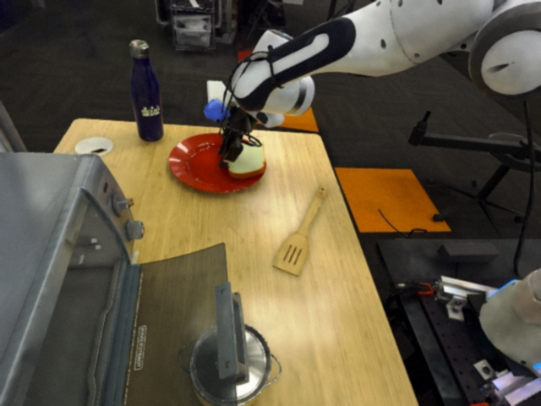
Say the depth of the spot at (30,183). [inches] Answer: 16.2 inches
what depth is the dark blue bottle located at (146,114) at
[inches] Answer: 33.4 inches
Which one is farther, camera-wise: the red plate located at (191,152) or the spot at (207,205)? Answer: The red plate located at (191,152)
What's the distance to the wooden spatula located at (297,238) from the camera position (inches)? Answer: 28.5 inches
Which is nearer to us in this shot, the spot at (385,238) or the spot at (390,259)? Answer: The spot at (390,259)
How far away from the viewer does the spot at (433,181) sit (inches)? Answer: 90.1 inches
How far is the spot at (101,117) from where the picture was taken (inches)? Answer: 95.6 inches
